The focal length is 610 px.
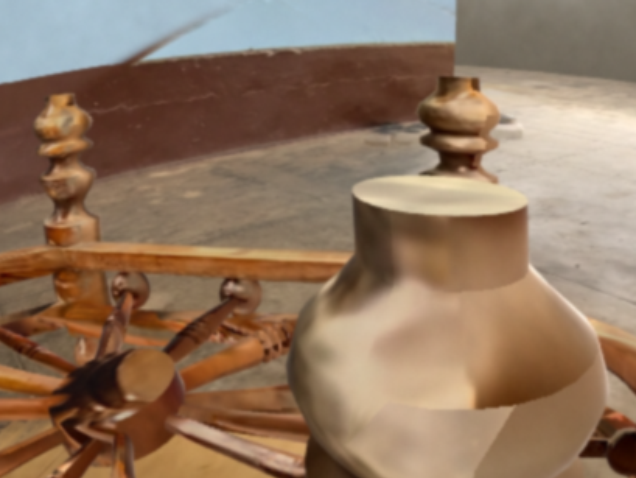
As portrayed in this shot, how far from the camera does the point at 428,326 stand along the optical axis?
89 millimetres

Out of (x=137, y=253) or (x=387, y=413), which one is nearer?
(x=387, y=413)

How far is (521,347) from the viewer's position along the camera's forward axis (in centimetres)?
8.6

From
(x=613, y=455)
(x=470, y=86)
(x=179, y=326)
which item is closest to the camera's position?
(x=613, y=455)

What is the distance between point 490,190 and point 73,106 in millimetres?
646

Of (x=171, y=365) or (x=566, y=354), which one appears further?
(x=171, y=365)

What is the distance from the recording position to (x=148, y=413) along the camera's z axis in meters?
0.393

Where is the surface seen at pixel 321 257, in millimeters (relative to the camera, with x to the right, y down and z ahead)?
(3, 18, 583)

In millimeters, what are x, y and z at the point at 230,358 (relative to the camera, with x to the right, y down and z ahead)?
(-72, 95, 487)

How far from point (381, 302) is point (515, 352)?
23mm

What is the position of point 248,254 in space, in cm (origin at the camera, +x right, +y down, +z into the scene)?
(-7.0, 1.5, 61.3)

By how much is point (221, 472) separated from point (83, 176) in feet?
1.222

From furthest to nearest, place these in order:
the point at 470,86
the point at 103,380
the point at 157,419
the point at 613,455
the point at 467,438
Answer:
the point at 470,86
the point at 103,380
the point at 157,419
the point at 613,455
the point at 467,438

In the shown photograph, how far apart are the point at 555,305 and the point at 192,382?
1.338 ft

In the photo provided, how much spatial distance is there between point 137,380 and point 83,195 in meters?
0.328

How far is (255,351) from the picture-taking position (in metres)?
0.500

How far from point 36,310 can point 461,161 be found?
0.510m

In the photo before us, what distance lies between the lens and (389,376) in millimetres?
88

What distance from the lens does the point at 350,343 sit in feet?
0.315

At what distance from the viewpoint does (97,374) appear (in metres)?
0.444

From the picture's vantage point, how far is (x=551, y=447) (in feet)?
0.265

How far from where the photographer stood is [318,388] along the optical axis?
3.85 inches
